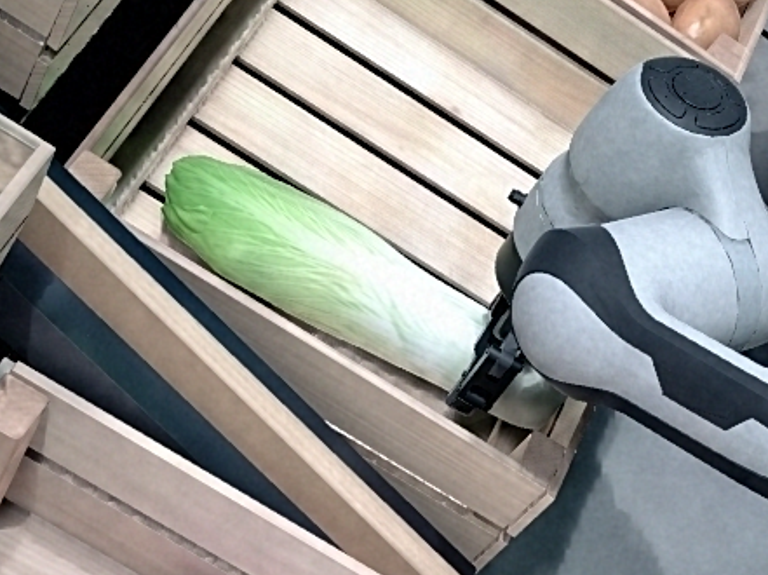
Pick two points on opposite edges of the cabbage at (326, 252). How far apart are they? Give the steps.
Real span ≈ 8.0 cm
Edge pixels: (292, 314), (347, 216)
Span in the image = √((347 - 292)² + (314 - 216)²) = 112 px
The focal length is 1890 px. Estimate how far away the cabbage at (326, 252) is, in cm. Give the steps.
Distance from the camera = focal length × real span / span in the image = 1890 × 8.0 / 112 = 135.0 cm
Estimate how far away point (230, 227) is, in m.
1.303
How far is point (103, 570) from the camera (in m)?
1.174
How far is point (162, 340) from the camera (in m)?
1.083
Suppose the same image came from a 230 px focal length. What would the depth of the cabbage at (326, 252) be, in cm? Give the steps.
Distance from the camera = focal length × real span / span in the image = 230 × 8.0 / 112 = 16.4 cm
